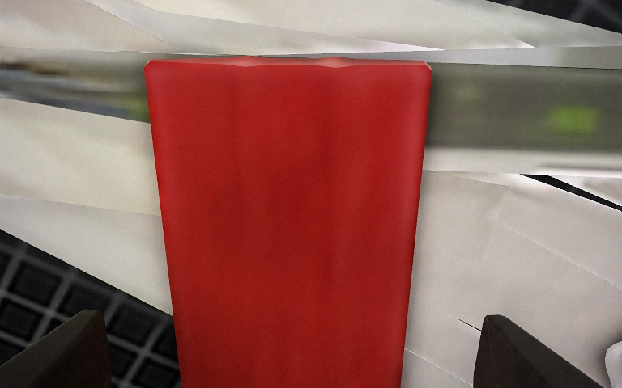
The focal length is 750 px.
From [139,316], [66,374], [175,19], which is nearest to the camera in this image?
[66,374]

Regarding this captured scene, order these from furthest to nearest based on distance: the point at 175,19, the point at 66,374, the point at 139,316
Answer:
the point at 139,316 > the point at 175,19 > the point at 66,374

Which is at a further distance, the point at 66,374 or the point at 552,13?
the point at 552,13

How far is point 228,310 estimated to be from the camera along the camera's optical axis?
0.449 feet

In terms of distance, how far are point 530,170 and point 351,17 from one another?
41 millimetres

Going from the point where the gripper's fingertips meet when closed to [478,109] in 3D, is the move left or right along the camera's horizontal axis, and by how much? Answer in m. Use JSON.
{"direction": "right", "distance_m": 0.030}

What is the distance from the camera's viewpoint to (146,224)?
0.133m

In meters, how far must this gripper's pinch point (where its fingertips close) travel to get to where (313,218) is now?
0.022

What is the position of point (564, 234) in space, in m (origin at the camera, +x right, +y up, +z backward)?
(0.046, -0.007, -0.136)

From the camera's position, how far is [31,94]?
12.0cm

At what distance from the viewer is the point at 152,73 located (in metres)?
0.113

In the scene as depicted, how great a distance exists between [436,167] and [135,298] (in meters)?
0.063

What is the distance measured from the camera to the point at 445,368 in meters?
0.152

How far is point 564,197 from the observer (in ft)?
0.434

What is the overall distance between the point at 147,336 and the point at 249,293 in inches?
1.11

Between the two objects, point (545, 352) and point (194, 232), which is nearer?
point (545, 352)

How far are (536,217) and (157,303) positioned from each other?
7.2cm

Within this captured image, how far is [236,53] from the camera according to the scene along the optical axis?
4.67 inches

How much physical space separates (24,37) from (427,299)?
85 millimetres

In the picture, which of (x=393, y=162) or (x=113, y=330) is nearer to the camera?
(x=393, y=162)

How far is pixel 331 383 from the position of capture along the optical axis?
145mm

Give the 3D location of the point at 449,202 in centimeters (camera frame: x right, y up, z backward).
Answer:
(2.4, -0.1, -13.1)

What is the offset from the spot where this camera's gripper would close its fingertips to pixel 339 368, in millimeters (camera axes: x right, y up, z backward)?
(8, -10, -29)

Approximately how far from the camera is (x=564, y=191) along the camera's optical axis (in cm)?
13.2

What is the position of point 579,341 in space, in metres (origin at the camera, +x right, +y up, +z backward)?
(0.053, -0.029, -0.148)

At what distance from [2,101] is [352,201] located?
5.9 cm

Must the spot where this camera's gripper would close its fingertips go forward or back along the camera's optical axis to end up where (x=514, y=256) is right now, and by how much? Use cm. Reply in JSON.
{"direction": "forward", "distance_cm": 2.3}
